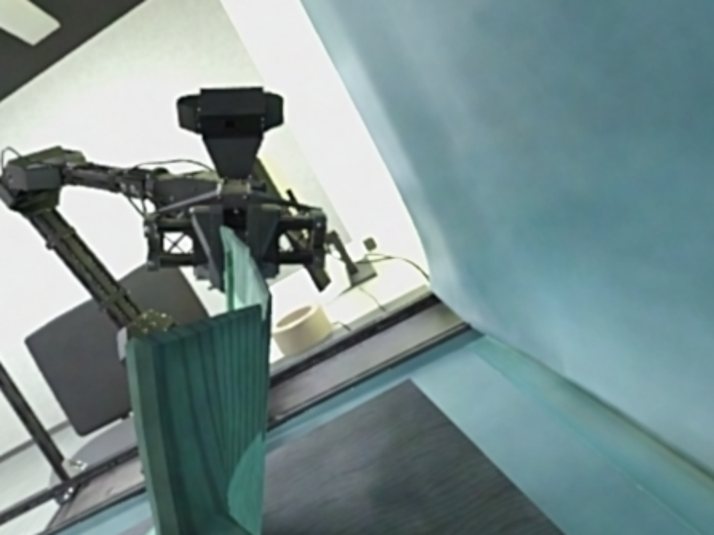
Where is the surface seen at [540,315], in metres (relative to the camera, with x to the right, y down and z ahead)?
(0.156, 0.047, 0.548)

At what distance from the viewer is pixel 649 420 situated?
425 millimetres

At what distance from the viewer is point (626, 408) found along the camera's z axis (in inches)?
17.63

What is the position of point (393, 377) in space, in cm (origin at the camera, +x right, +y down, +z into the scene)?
(3.1, 13.8, 67.8)

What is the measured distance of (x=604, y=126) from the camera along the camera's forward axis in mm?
323

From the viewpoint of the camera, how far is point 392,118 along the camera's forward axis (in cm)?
63.6

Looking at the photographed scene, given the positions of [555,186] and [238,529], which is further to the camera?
[555,186]

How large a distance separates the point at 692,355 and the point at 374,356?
45.5 centimetres

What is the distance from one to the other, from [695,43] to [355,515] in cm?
26.8

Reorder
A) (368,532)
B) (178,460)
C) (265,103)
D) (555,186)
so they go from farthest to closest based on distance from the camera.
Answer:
1. (265,103)
2. (555,186)
3. (368,532)
4. (178,460)

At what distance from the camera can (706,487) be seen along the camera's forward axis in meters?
0.372

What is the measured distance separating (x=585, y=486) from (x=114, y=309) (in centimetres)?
54.6

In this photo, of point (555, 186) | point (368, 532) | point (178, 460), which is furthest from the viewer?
point (555, 186)

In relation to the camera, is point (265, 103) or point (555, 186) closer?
point (555, 186)

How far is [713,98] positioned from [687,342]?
161mm

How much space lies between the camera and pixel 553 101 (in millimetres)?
351

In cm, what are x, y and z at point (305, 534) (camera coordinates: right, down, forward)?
(-3.5, 15.8, 30.6)

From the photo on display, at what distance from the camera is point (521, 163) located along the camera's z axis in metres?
0.432

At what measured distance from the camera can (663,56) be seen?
0.860 ft

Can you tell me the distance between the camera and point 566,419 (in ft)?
1.576

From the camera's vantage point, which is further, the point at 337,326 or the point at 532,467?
the point at 337,326

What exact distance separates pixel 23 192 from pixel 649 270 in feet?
2.129

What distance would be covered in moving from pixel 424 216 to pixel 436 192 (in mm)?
104
